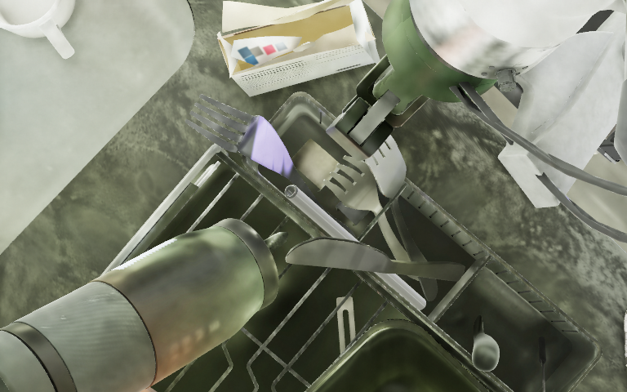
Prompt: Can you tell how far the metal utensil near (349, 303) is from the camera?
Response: 4.3 feet

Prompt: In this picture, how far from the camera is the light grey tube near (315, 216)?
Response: 3.8 feet

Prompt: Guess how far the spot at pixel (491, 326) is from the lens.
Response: 4.3 feet

